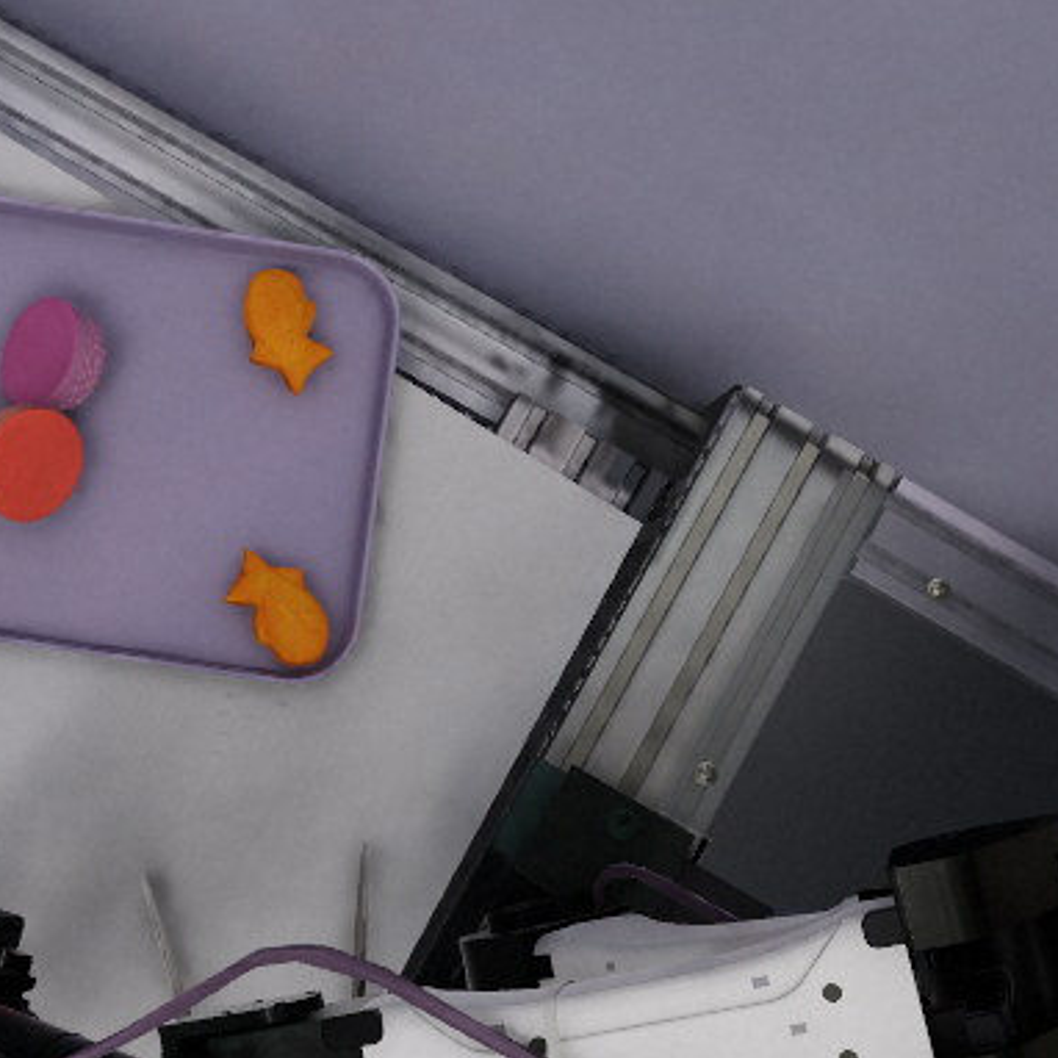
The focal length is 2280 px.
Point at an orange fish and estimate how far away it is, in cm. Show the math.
Location: (278, 588)
Endpoints: (230, 590), (329, 632)
Span in pixels = √((329 − 230)² + (632 − 590)²) = 108 px
True span ≈ 5.3 cm
Depth = focal length × true span / span in pixels = 2280 × 5.3 / 108 = 111.9 cm
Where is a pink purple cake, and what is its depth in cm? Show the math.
Location: (67, 353)
Endpoints: (45, 406), (64, 299)
Span in pixels = √((64 − 45)² + (406 − 299)²) = 109 px
True span ≈ 5.4 cm
Depth = focal length × true span / span in pixels = 2280 × 5.4 / 109 = 113.0 cm
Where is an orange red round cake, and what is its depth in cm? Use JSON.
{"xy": [45, 455], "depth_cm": 110.7}
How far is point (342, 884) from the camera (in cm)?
112.5
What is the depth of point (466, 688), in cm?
114.3
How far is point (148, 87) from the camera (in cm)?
122.7
